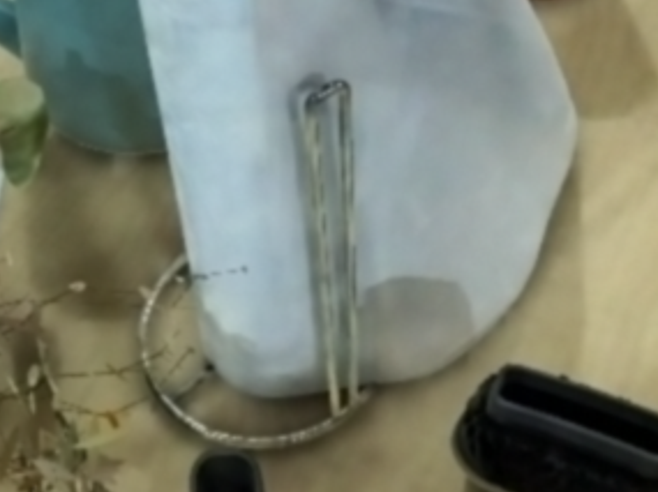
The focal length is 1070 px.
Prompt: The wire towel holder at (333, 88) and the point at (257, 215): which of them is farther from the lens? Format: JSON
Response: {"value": "point at (257, 215)"}

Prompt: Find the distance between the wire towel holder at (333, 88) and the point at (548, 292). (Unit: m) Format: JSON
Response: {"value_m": 0.266}

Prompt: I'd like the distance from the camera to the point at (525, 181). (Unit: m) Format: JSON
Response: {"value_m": 0.523}

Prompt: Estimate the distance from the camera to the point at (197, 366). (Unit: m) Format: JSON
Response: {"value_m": 0.530}

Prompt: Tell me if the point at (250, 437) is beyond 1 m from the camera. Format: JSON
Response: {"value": false}

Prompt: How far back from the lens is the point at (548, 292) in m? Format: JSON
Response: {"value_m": 0.550}

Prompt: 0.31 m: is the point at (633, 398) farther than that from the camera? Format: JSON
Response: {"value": true}

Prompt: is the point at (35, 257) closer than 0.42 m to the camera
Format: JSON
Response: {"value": false}

